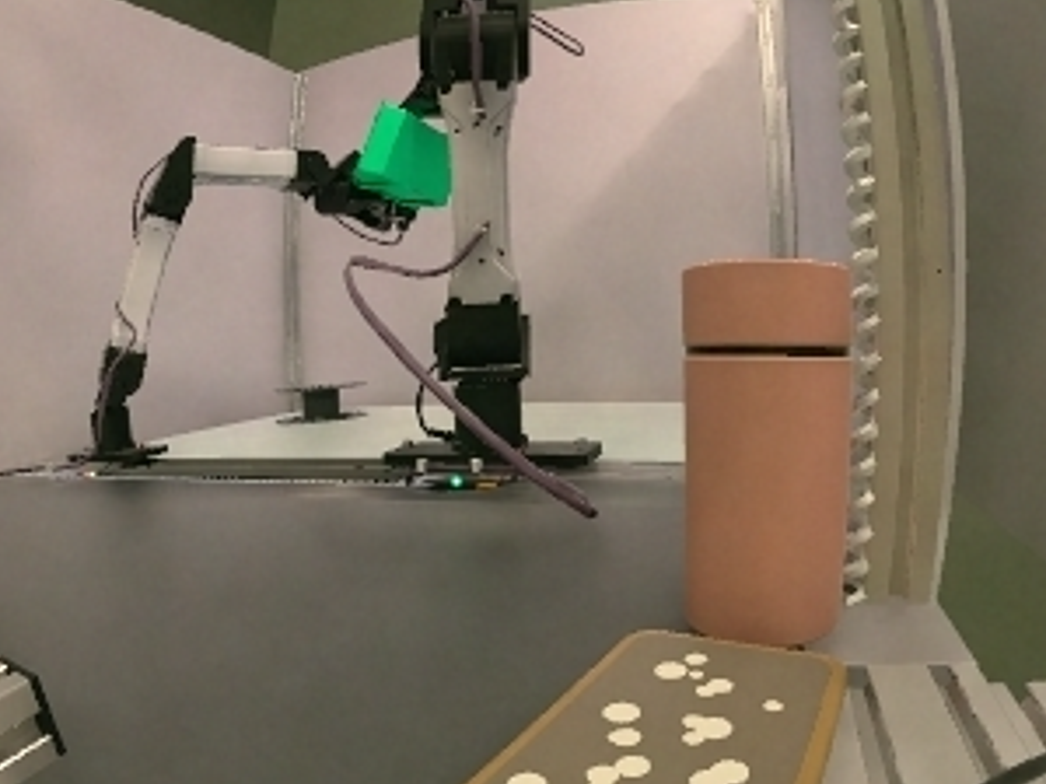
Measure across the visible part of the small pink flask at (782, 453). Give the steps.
True size ~ 5.6 cm
Endpoints: (685, 453), (850, 453)
Size in pixels = 850 - 685 = 165 px
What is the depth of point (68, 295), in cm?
81.3
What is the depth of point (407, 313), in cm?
140.0
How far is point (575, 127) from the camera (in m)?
1.240
